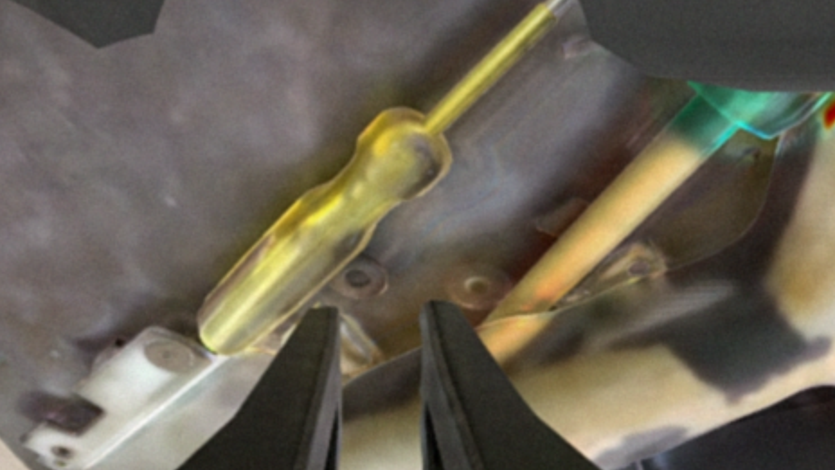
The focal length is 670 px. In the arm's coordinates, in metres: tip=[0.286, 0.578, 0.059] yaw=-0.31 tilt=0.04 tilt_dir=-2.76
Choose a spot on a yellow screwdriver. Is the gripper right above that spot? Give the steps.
Yellow screwdriver: pixel (297, 254)
Going straight down, the gripper lands at: (383, 215)
Offset right in the picture ≈ -0.017 m
Offset up in the picture ≈ -0.006 m
Picture right, in the arm's axes = (cos(yaw), sin(yaw)) = (cos(-0.31), sin(-0.31)) = (0.952, -0.305)
Picture up, in the arm's axes = (-sin(yaw), cos(yaw)) = (0.305, 0.952)
Move = offset right × picture right + offset up × picture up = -0.017 × (0.952, -0.305) + (-0.006) × (0.305, 0.952) = (-0.018, -0.001) m
Goal = tip + move = (0.286, 0.578) + (-0.018, -0.001) = (0.268, 0.577) m
Distance to move = √((-0.018)² + (-0.001)²) = 0.018 m
Lined up (within 0.02 m)? 0.018 < 0.02, so yes
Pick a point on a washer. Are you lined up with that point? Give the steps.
Washer: pixel (371, 269)
Going straight down, the gripper lands at: (383, 215)
Offset right in the picture ≈ -0.002 m
Offset up in the picture ≈ -0.022 m
Picture right, in the arm's axes = (cos(yaw), sin(yaw)) = (cos(-0.31), sin(-0.31)) = (0.952, -0.305)
Picture up, in the arm's axes = (-sin(yaw), cos(yaw)) = (0.305, 0.952)
Move = offset right × picture right + offset up × picture up = -0.002 × (0.952, -0.305) + (-0.022) × (0.305, 0.952) = (-0.009, -0.020) m
Goal = tip + move = (0.286, 0.578) + (-0.009, -0.020) = (0.277, 0.558) m
Distance to move = √((-0.009)² + (-0.020)²) = 0.022 m
Lined up (within 0.02 m)? 0.022 ≥ 0.02, so no
